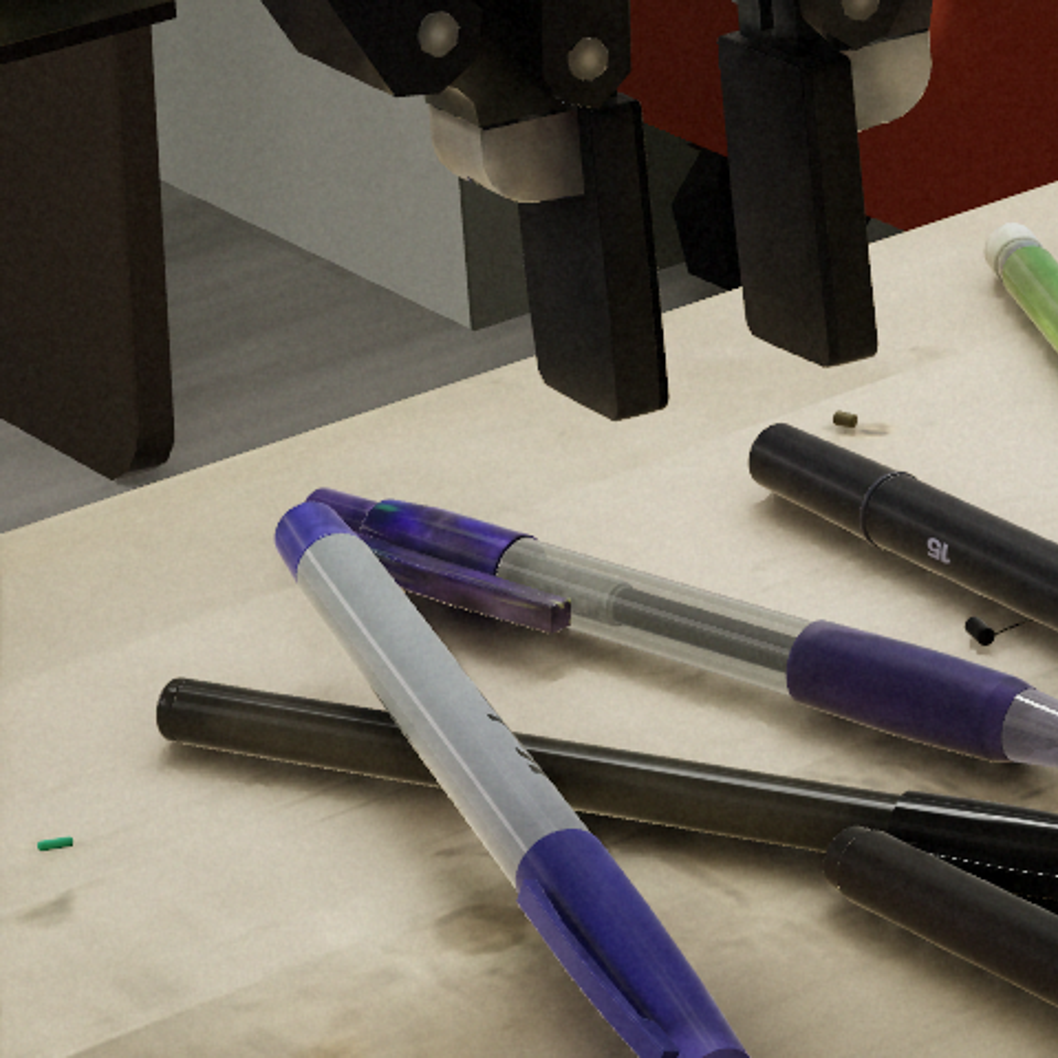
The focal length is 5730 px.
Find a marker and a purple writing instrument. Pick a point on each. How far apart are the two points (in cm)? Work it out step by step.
Marker: at (338, 594), depth ≈ 73.5 cm
Purple writing instrument: at (935, 697), depth ≈ 72.1 cm
Difference in the image plane ≈ 7.7 cm
Depth difference = 73.5 − 72.1 = 1.4 cm
Distance = √(difference in the image plane² + depth difference²) = √(7.7² + 1.4²) = 7.8 cm
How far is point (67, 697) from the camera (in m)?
0.758
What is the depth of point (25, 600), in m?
0.786
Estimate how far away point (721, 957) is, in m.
0.682
